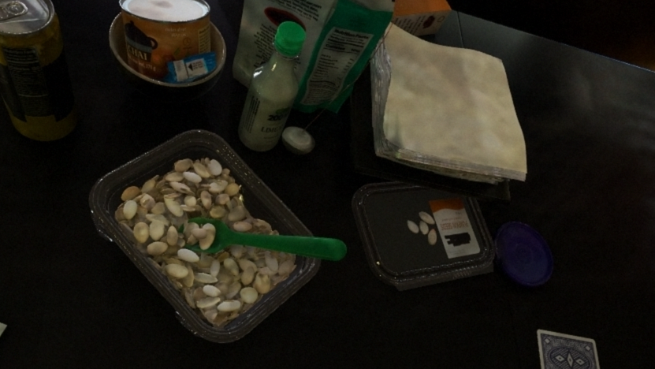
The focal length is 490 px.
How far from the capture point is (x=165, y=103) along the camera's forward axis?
1.865ft

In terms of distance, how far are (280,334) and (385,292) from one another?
0.128m

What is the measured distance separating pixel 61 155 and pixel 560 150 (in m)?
0.675

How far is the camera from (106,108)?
0.542m

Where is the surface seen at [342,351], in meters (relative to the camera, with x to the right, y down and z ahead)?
(0.016, 0.171, 0.487)

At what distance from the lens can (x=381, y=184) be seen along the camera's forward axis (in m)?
0.598

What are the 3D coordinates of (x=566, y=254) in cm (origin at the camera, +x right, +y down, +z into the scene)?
(32.7, 9.6, 64.9)

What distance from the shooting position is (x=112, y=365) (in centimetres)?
42.0

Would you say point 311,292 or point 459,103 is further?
point 459,103

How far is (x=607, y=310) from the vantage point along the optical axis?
0.623 metres

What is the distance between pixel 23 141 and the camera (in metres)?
0.496

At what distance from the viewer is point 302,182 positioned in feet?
1.880

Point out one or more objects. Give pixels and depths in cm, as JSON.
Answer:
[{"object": "orange tin", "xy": [164, 41], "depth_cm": 49.3}, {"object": "drink can", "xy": [34, 39], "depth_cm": 39.6}]

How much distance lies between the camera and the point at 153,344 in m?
0.437

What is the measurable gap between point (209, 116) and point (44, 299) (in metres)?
0.256

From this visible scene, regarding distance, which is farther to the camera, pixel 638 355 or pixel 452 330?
pixel 638 355

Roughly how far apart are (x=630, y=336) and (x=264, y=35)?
0.592 metres

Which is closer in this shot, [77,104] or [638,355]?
[77,104]
